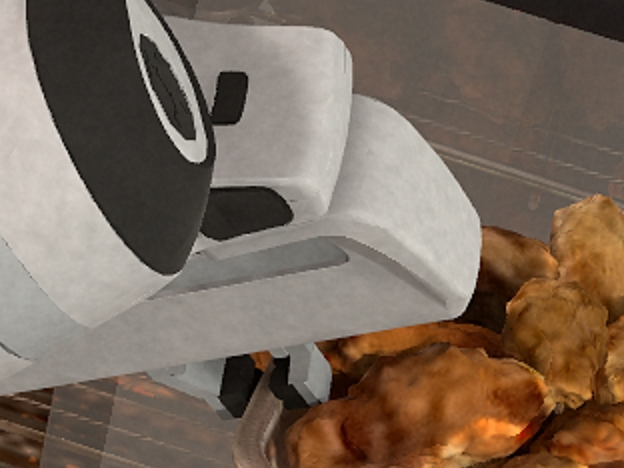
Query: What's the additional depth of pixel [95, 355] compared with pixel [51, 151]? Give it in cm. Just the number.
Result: 22.4
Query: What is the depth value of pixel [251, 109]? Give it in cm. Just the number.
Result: 81.0
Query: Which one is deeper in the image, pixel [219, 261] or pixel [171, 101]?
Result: pixel [219, 261]
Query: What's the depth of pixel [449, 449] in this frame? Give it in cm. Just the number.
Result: 90.0
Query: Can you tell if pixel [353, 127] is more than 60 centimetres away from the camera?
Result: yes
